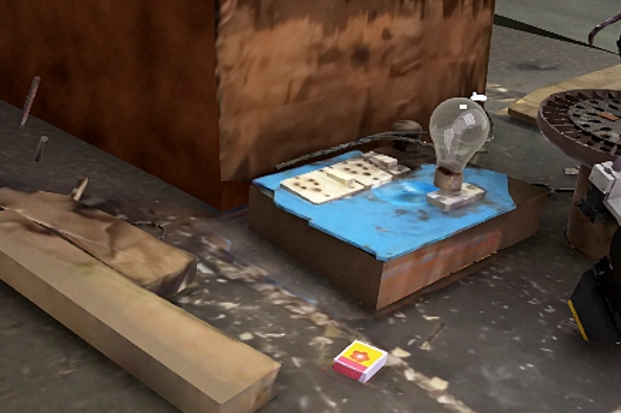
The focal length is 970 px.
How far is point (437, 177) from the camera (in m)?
0.919
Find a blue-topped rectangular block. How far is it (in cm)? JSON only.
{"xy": [314, 211], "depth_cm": 88.8}
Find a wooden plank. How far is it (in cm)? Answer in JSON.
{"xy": [116, 326], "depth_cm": 72.7}
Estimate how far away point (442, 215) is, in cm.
89.5
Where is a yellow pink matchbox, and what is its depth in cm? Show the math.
Pixel: (365, 365)
Edges: (340, 353), (378, 369)
Size in the image = √((378 - 340)² + (369 - 353)²) = 41 px
Physical size ≈ 3.2 cm
Depth = focal length × physical size / size in the image = 970 × 3.2 / 41 = 75.7 cm
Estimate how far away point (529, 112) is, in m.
1.276
